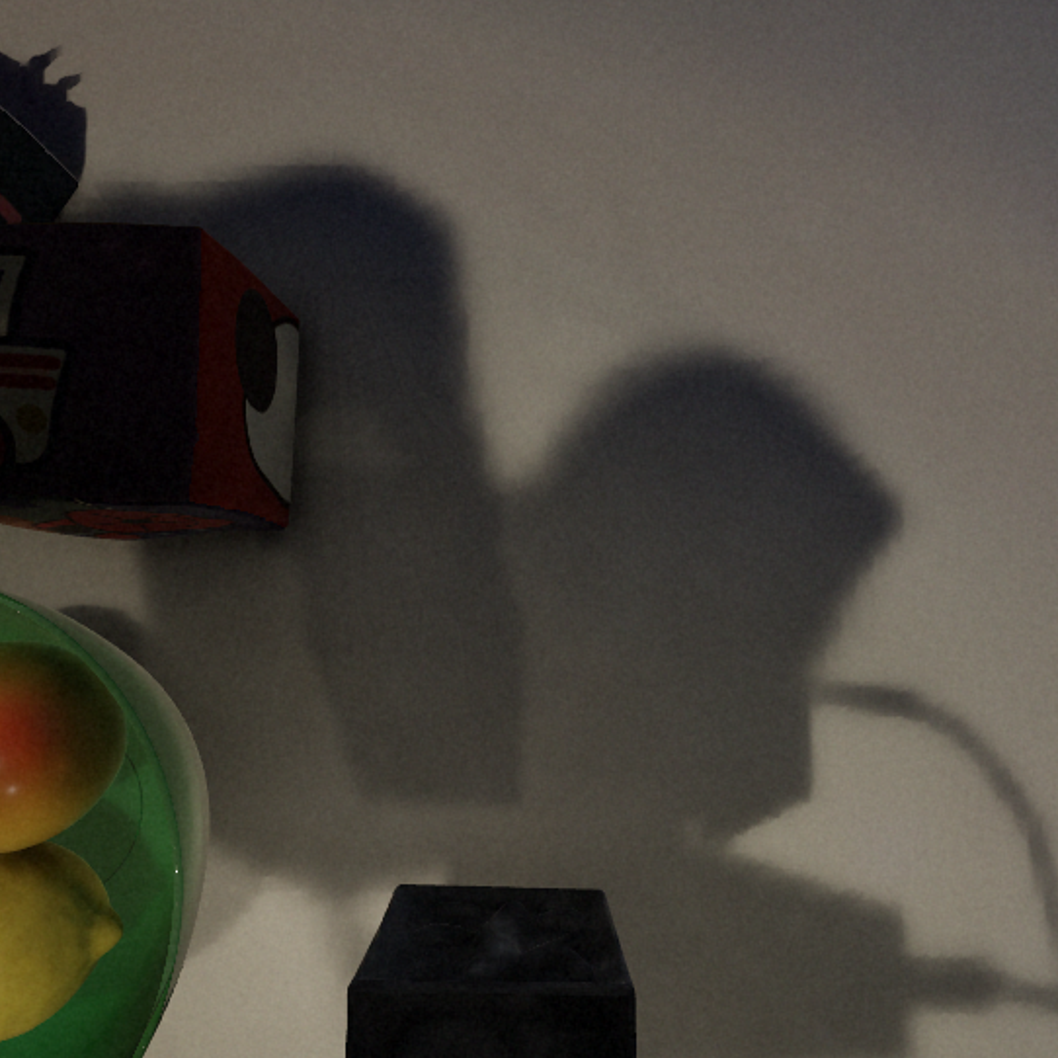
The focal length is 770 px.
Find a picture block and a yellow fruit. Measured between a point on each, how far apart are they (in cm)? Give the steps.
Picture block: at (143, 354), depth ≈ 19.7 cm
Yellow fruit: at (45, 906), depth ≈ 21.4 cm
Offset across the image ≈ 15.3 cm
Depth offset = 21.4 − 19.7 = 1.7 cm
Straight-line distance = √(offset across the image² + depth offset²) = √(15.3² + 1.7²) = 15.4 cm
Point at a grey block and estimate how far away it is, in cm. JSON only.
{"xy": [514, 1021], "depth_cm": 14.7}
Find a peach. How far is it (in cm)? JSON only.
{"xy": [49, 736], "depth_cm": 21.0}
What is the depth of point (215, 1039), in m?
0.25
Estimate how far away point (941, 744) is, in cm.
26.4
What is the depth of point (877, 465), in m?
0.28
